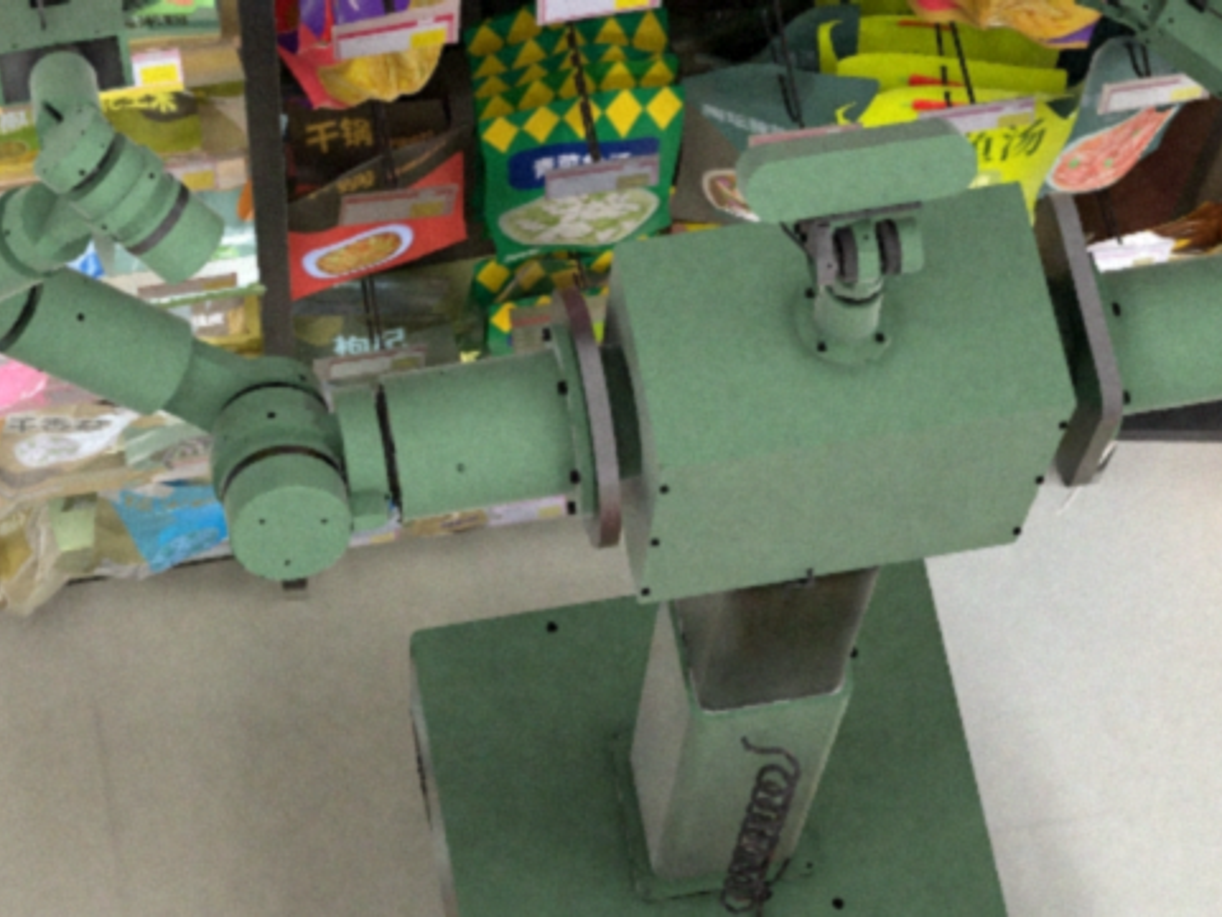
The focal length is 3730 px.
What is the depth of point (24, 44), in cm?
242.2
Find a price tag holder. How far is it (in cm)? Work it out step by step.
Position in the image: (434, 29)
Opposite edges: (331, 34), (457, 16)
Size in pixels = √((457 - 331)² + (34 - 16)²) = 127 px
Actual size ≈ 10.1 cm
Depth = focal length · actual size / size in pixels = 3730 · 10.1 / 127 = 296.6 cm
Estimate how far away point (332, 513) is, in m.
2.620
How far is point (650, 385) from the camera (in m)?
2.598
